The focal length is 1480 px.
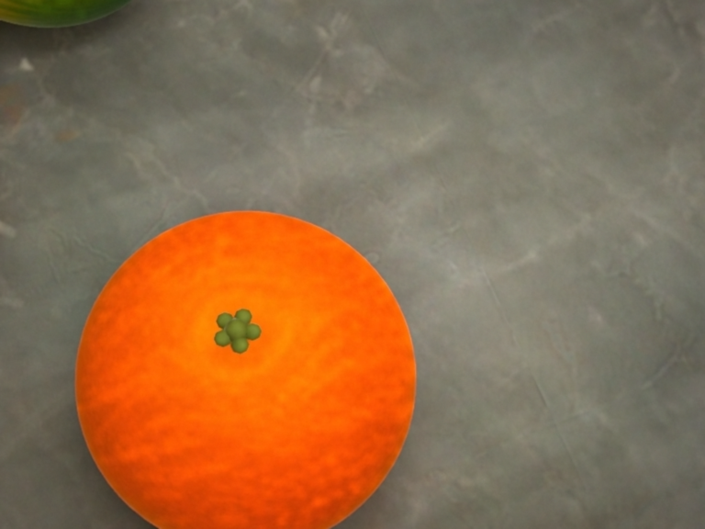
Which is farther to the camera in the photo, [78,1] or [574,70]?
[574,70]

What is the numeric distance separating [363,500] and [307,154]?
0.352ft

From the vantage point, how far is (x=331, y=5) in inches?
16.29

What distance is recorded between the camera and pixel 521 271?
383 millimetres

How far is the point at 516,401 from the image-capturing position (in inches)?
14.54

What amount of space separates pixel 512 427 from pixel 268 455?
8.6 cm

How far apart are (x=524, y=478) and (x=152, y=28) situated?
0.526ft

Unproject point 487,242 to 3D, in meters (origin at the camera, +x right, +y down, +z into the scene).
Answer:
(0.035, -0.006, 0.386)

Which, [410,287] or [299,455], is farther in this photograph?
[410,287]

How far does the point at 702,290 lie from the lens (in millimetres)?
381

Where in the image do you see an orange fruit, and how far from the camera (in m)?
[253, 332], 0.305 m

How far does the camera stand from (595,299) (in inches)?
14.95

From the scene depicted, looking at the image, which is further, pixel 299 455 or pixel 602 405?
pixel 602 405

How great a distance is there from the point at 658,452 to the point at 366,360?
93 millimetres

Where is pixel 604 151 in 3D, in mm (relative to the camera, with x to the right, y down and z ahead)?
(67, -30, 396)

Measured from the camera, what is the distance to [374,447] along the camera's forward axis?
0.316 m

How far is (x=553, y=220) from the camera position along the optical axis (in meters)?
0.388

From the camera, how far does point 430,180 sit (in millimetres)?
393
